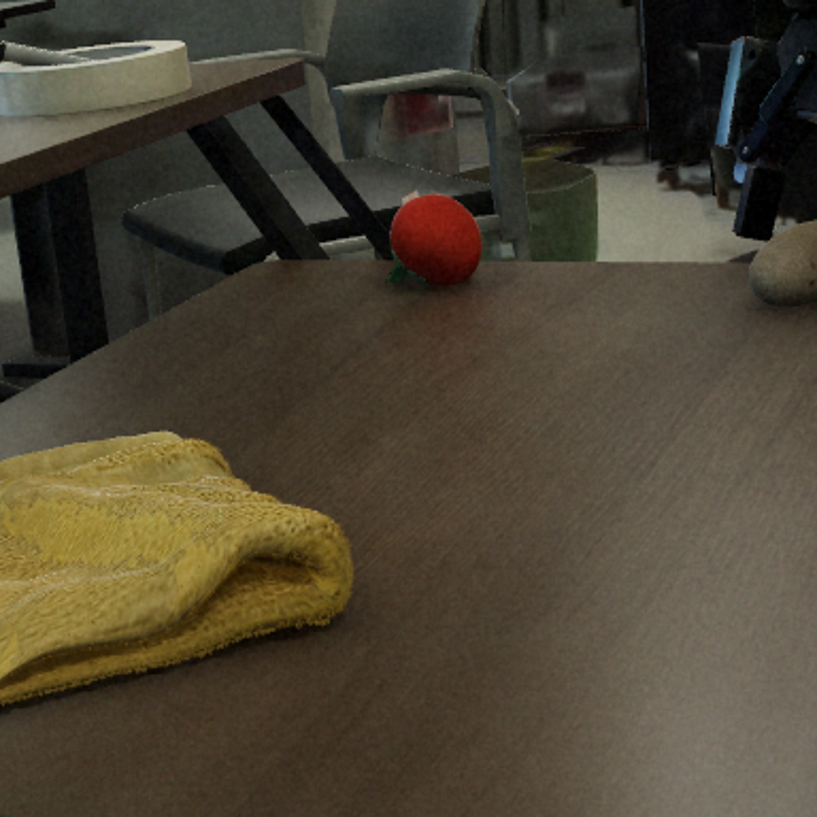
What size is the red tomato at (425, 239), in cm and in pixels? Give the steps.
Actual span ≈ 5.4 cm
Endpoints: (389, 236), (482, 244)
Span in the image = √((482 - 389)² + (244 - 236)²) = 93 px
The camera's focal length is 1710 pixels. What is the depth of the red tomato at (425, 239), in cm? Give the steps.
Distance = focal length · actual span / span in the image = 1710 · 5.4 / 93 = 99.3 cm
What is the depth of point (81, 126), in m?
0.859
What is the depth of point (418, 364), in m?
0.851
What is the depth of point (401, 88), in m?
2.318
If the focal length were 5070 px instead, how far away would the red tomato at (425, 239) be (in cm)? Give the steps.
Distance = focal length · actual span / span in the image = 5070 · 5.4 / 93 = 294.4 cm
